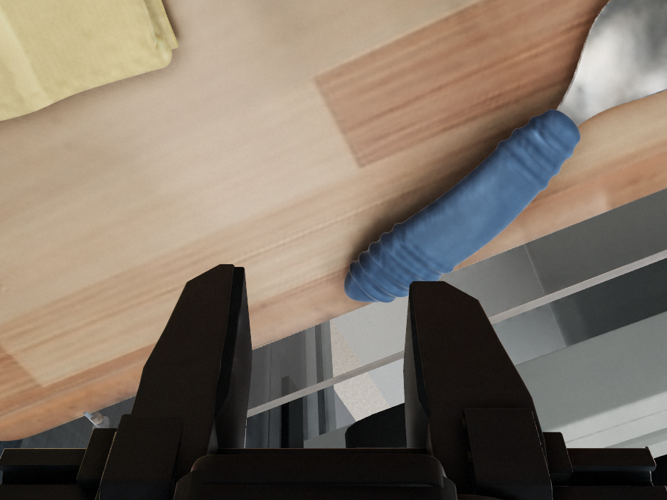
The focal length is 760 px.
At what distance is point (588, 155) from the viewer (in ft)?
0.705

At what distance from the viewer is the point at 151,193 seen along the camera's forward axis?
0.216 m

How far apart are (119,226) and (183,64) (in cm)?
5.5

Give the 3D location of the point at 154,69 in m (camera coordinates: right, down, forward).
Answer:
(-0.044, -0.044, 0.186)

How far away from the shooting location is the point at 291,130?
20.6 cm

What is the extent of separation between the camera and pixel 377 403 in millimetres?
1037

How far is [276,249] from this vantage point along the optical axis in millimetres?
230

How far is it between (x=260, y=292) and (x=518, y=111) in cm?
9.5

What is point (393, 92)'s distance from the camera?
0.658 ft

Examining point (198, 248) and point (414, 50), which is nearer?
point (414, 50)

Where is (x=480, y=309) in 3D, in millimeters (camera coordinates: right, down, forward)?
(26, 11, 135)

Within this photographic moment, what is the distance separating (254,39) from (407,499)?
0.463 ft

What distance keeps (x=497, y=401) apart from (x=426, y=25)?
0.356ft

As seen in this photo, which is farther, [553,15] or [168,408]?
[553,15]

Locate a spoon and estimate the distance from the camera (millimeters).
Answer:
(663, 44), 192 millimeters

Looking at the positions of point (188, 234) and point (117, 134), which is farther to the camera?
point (188, 234)

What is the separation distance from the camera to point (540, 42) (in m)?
0.194

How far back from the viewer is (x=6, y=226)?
0.722 ft
